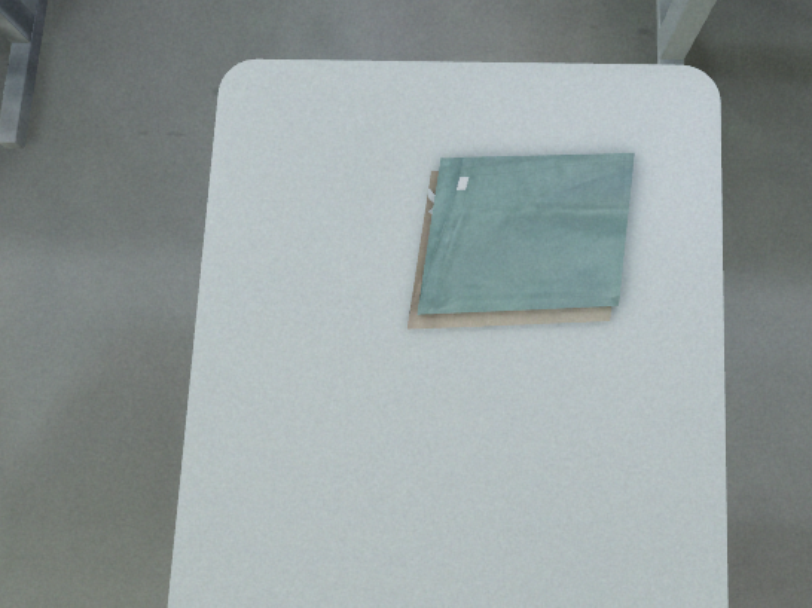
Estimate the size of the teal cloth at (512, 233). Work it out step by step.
Actual size ≈ 22.1 cm
Edge pixels: (428, 236), (626, 231)
Apparent size = √((626 - 428)² + (236 - 231)²) = 198 px
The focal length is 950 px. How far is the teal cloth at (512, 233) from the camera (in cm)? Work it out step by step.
Depth = focal length · actual size / apparent size = 950 · 22.1 / 198 = 106.0 cm
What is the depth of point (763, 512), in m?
1.819
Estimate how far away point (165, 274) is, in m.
2.062
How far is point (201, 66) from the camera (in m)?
2.158
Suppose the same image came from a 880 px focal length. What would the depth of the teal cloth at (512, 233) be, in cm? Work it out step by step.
Depth = focal length · actual size / apparent size = 880 · 22.1 / 198 = 98.2 cm
